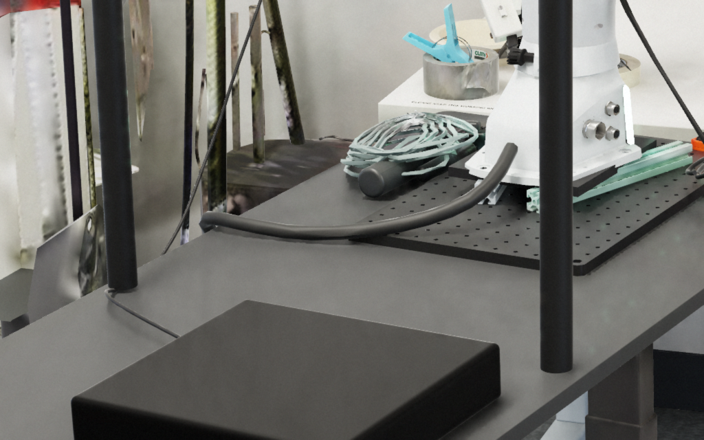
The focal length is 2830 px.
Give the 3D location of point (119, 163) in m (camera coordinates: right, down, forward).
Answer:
(-0.251, -0.060, 3.052)

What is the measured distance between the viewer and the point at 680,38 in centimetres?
405.7

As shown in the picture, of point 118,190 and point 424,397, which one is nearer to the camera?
point 424,397

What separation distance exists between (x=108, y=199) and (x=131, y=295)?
0.110 m

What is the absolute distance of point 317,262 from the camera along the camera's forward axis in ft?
10.389

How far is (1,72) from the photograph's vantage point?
13.768ft

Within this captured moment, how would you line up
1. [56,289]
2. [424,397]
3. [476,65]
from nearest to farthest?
[424,397] < [476,65] < [56,289]

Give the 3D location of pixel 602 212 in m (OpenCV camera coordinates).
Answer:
(0.288, -0.008, 3.250)

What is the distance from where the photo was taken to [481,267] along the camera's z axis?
10.267 ft

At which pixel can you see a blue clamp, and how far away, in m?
[441,53], 3.819 m

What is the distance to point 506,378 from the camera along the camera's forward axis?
281.4cm

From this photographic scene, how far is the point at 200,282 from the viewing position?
312.1 centimetres

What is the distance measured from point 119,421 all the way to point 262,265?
559 millimetres

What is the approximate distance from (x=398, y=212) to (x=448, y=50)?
1.908 feet

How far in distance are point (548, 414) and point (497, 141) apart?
609 millimetres

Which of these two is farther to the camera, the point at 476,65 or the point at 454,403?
the point at 476,65

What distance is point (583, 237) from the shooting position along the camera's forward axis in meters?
3.170

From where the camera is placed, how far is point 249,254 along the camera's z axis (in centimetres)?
320.6
